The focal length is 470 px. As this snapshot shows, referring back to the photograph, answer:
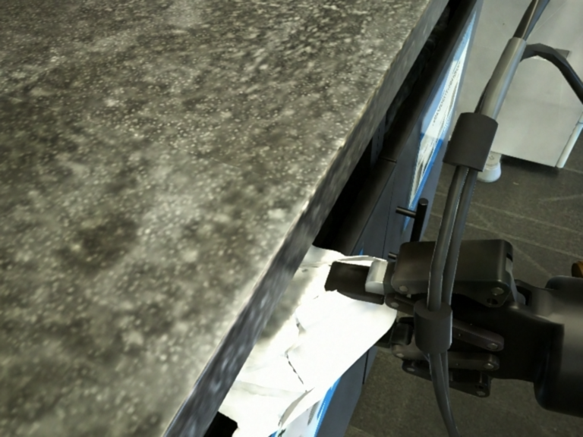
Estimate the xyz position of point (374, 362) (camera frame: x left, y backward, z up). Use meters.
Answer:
(-0.185, -1.053, -0.320)

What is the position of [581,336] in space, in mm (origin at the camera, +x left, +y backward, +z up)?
(-143, -234, -58)

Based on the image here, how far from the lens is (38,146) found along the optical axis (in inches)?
9.99

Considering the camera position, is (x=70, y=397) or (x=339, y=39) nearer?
(x=70, y=397)

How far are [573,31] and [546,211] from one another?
0.464 metres

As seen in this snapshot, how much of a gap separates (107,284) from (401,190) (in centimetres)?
44.5

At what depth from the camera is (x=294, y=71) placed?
283mm

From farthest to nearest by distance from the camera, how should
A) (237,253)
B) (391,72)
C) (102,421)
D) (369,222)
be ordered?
(369,222)
(391,72)
(237,253)
(102,421)

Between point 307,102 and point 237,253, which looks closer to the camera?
point 237,253

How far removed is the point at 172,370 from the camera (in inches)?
6.66

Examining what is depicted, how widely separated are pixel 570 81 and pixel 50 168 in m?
0.248

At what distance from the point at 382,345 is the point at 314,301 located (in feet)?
0.223

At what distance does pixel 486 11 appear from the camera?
110.5 cm

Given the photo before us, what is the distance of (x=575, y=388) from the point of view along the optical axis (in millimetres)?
235

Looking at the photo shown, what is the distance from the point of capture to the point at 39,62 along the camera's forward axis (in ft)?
1.011

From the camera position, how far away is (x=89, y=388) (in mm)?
167

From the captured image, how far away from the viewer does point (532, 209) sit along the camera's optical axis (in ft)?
4.245
